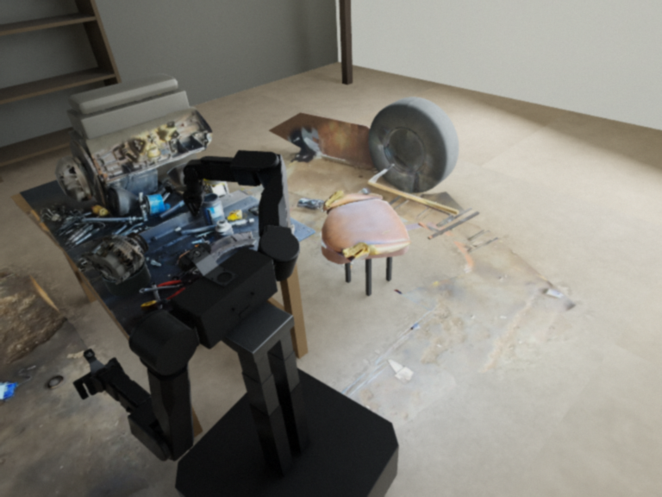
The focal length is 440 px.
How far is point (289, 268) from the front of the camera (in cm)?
126.8

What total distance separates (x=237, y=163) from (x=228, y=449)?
100.3 centimetres

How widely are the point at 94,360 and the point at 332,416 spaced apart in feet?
2.78

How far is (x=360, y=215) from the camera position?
2.33 m

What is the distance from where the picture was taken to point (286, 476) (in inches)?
57.71

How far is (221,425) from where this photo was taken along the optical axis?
1.63 metres

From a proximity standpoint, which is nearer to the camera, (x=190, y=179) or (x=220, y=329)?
(x=220, y=329)

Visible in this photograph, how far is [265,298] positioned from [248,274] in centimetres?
10.8

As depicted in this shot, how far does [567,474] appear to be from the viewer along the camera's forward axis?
165.9 centimetres

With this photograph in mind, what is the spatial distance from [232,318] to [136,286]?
0.57m

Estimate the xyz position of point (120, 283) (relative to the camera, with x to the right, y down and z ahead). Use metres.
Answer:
(-0.710, 0.118, 1.476)

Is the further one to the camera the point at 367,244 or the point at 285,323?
the point at 367,244

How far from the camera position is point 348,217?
2.33m

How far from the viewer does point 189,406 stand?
1157 millimetres

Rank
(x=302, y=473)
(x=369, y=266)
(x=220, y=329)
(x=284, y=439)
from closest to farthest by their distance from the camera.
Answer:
(x=220, y=329)
(x=284, y=439)
(x=302, y=473)
(x=369, y=266)

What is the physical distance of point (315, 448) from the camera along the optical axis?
154.0cm

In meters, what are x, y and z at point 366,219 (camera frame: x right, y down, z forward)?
(0.188, -0.152, 2.302)
